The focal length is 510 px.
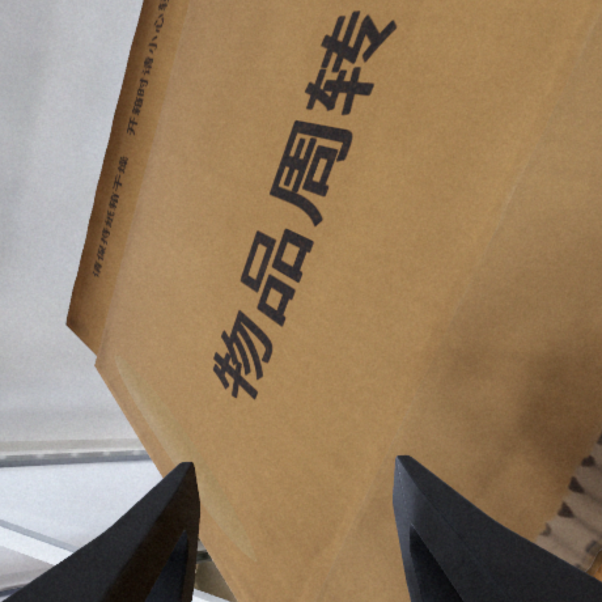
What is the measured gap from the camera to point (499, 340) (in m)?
0.151

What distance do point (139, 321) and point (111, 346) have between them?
4.8cm

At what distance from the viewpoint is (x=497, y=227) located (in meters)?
0.158

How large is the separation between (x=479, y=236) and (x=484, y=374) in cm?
4.2

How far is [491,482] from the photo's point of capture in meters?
0.146

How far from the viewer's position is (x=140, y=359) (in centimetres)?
32.2

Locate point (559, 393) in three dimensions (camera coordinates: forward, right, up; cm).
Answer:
(13.8, 6.7, -2.5)

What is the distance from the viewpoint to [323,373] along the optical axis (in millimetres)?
199

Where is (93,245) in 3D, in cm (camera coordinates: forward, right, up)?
(39.7, -16.7, 4.3)

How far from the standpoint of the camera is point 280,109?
0.806 ft

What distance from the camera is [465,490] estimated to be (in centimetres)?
15.1

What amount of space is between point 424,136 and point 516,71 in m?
0.032

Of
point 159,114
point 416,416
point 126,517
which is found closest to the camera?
point 126,517

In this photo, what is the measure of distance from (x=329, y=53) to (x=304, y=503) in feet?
0.613

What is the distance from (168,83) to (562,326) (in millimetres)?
301

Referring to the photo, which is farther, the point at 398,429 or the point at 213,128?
the point at 213,128

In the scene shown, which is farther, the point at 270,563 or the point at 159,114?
the point at 159,114

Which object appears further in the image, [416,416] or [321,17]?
[321,17]

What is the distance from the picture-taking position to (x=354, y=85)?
211mm

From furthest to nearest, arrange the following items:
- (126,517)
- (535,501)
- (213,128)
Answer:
(213,128), (535,501), (126,517)

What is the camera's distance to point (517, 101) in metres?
0.160

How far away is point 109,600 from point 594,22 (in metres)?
0.173

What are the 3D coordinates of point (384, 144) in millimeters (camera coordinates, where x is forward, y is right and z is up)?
(195, 29, 56)
